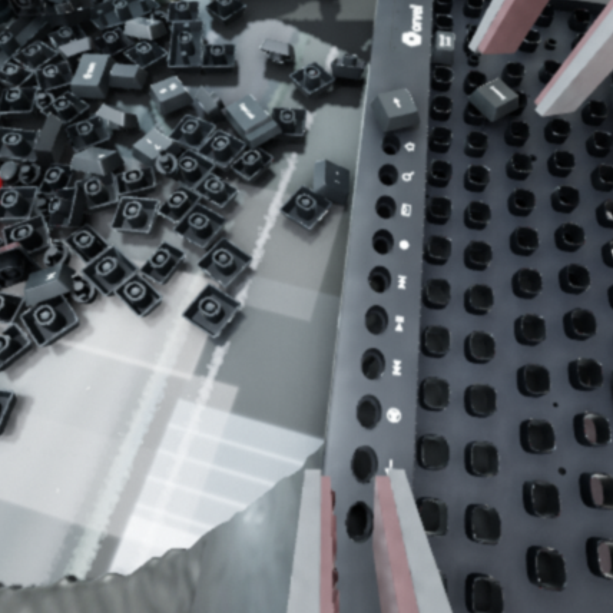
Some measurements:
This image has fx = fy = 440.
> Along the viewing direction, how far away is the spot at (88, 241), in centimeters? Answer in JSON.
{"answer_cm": 19}
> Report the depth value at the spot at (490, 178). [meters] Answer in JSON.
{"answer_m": 0.19}
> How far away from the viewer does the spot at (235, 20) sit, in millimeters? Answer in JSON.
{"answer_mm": 256}
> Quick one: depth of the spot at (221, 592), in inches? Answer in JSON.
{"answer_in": 6}
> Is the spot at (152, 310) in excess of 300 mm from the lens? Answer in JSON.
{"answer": false}
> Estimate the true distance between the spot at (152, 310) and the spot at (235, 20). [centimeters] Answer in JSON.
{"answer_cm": 19}
